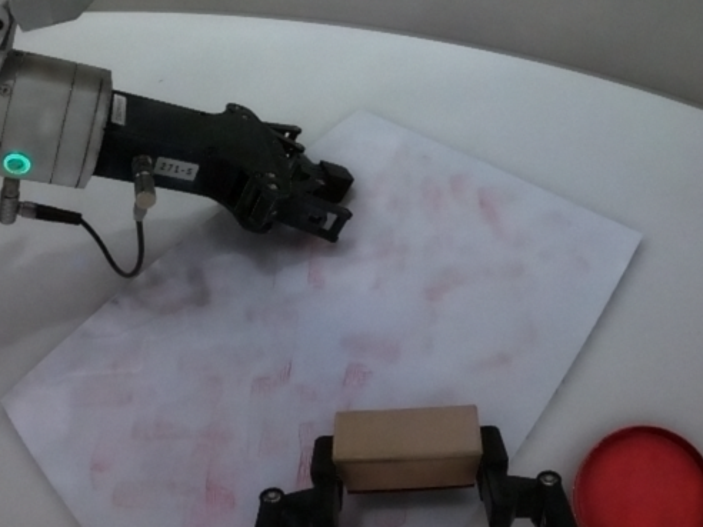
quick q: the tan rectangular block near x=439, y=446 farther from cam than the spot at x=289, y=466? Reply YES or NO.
NO

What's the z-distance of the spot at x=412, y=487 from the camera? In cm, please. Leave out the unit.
16.9

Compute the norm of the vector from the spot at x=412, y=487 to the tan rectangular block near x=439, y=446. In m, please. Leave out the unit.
0.030

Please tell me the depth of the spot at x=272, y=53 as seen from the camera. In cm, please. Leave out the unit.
45.5

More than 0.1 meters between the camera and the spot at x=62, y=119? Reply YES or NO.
YES

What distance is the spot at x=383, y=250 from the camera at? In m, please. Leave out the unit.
0.277

